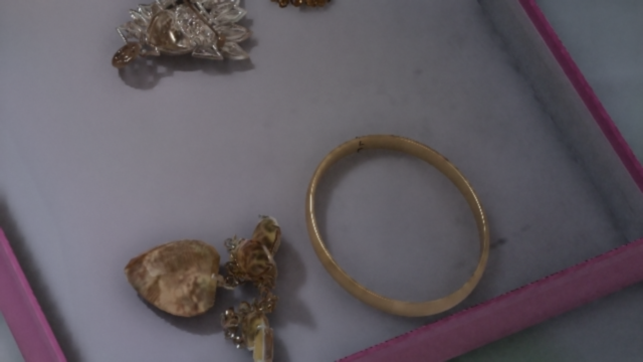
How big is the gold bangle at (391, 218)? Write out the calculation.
True size: about 6.5 cm
Endpoints: (327, 154), (467, 295)
Size in pixels = sqrt((467 - 327)^2 + (295 - 154)^2) = 199 px
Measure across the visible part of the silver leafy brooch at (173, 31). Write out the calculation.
True size: about 4.1 cm
Endpoints: (119, 35), (242, 27)
Size in pixels = sqrt((242 - 119)^2 + (35 - 27)^2) = 123 px
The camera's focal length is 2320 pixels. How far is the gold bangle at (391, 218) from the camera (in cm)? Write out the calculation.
Depth = focal length * true size / size in pixels = 2320 * 6.5 / 199 = 75.8 cm
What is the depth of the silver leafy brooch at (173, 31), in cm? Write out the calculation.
Depth = focal length * true size / size in pixels = 2320 * 4.1 / 123 = 77.3 cm
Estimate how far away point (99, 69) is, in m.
0.75
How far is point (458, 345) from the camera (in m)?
0.70
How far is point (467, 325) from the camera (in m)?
0.69
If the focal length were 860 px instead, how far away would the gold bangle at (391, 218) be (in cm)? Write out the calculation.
Depth = focal length * true size / size in pixels = 860 * 6.5 / 199 = 28.1 cm
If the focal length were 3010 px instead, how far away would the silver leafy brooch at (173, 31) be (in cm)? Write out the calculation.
Depth = focal length * true size / size in pixels = 3010 * 4.1 / 123 = 100.3 cm
